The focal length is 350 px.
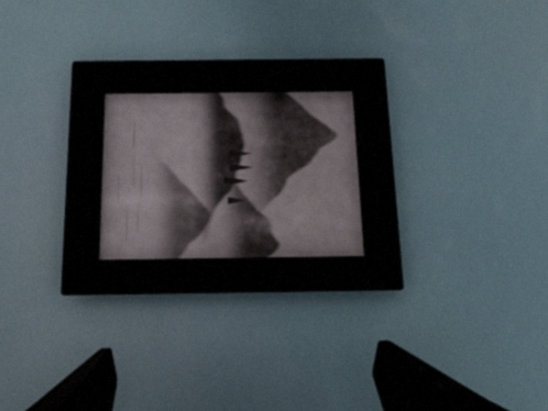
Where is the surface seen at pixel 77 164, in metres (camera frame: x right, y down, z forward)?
(-0.090, -0.019, 0.151)

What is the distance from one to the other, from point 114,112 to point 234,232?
0.269ft

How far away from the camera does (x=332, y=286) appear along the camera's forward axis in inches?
6.31

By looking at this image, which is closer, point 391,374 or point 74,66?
point 391,374

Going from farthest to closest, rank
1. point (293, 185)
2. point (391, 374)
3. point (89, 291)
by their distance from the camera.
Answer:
point (293, 185) → point (89, 291) → point (391, 374)

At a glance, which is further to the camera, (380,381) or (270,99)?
(270,99)

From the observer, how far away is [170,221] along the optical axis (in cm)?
15.7

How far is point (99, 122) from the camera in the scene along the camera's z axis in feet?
0.51

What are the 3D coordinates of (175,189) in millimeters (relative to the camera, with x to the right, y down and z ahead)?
(-46, -8, 160)

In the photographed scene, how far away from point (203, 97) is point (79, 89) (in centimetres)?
5.9

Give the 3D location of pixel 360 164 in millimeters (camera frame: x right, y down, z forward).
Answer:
(39, -19, 174)

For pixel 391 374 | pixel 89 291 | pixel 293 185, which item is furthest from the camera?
pixel 293 185

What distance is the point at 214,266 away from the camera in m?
0.15

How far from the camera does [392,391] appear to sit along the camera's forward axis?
0.10 metres

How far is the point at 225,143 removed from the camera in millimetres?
168

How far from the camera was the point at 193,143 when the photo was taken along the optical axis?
166mm

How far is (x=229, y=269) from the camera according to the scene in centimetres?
15.4

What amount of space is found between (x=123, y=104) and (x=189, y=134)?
0.04 metres

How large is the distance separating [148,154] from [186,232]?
0.137ft

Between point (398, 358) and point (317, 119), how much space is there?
0.12 metres

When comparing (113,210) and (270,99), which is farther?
(270,99)

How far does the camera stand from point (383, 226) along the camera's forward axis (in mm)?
169

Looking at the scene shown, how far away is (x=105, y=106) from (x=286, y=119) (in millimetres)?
88
